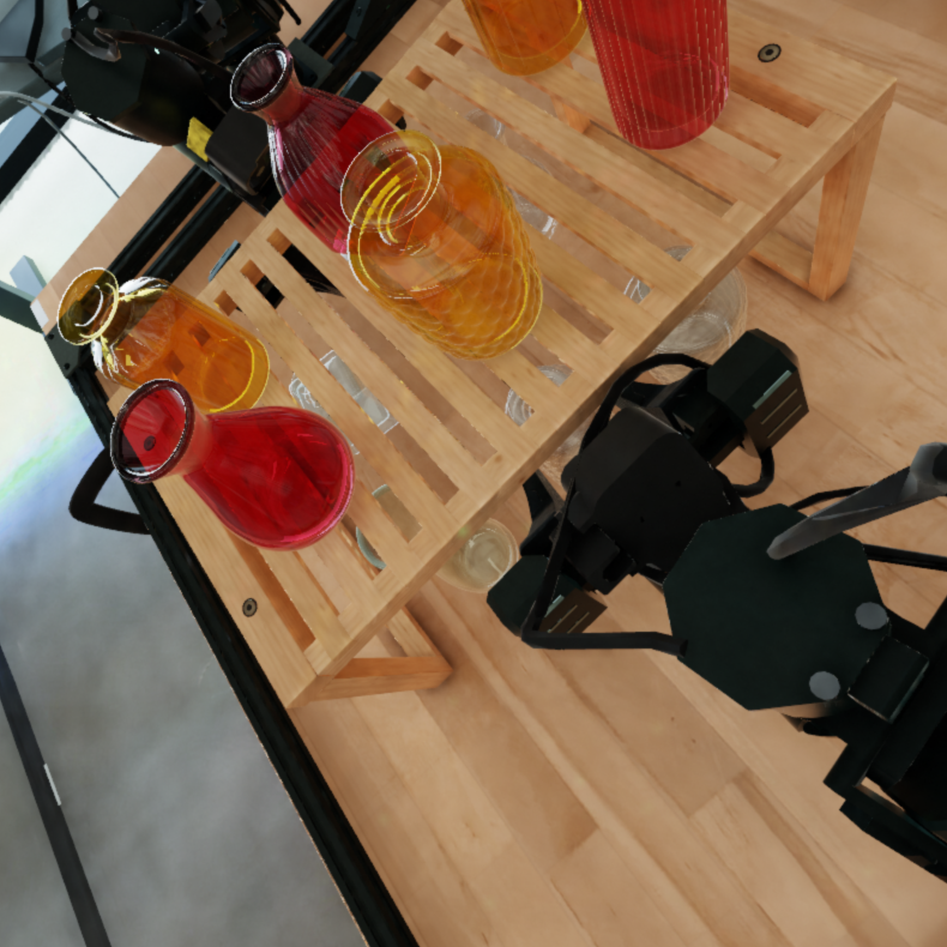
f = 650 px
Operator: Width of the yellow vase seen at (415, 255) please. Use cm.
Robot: 7.1
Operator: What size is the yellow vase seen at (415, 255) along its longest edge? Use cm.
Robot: 10.4
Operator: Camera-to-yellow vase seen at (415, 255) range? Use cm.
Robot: 25.4
